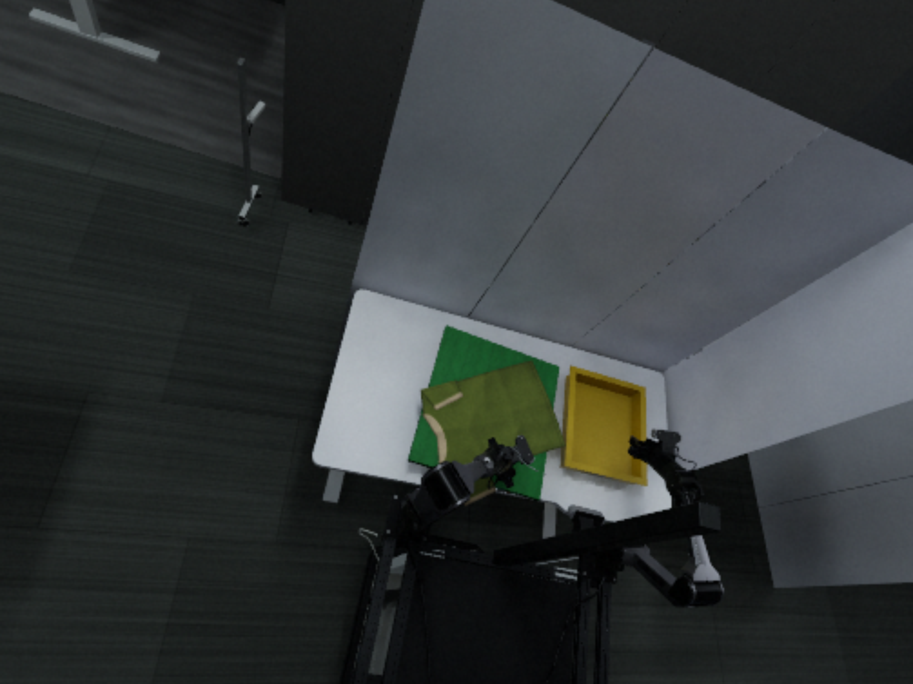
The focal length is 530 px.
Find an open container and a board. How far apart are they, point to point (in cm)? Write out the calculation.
Open container: pixel (596, 443), depth ~ 181.8 cm
Board: pixel (454, 356), depth ~ 168.8 cm
Gap in the image plane ~ 56.5 cm
Depth gap = 181.8 - 168.8 = 13.0 cm
Straight-line distance = sqrt(gap in the image plane**2 + depth gap**2) = sqrt(56.5**2 + 13.0**2) = 58.0 cm
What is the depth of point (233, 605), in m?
1.910
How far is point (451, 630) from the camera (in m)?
1.438
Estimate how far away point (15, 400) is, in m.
1.940
